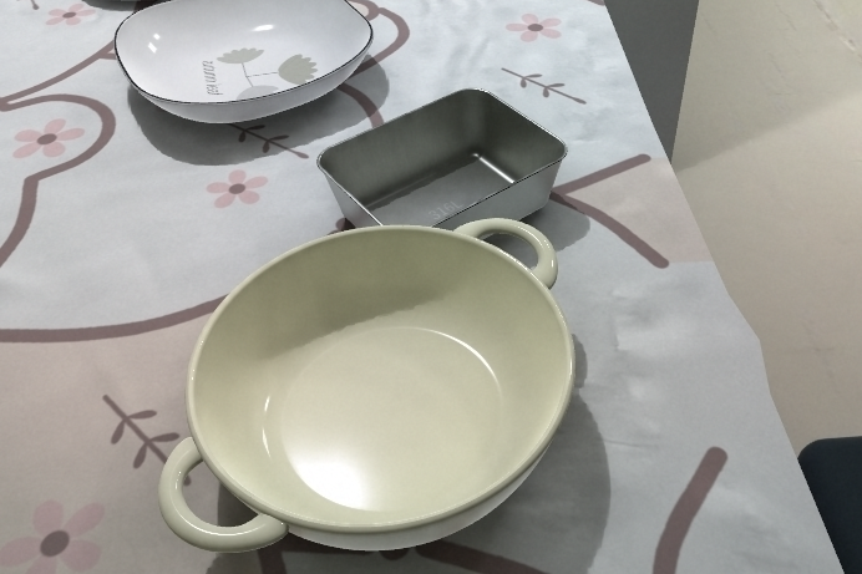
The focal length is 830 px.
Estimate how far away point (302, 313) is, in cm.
44.1
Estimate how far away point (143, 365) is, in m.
0.44
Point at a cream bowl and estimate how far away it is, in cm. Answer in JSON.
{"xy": [473, 374], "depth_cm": 42.7}
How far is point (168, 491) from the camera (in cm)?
32.6
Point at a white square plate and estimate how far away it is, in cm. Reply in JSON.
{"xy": [308, 28], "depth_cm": 70.0}
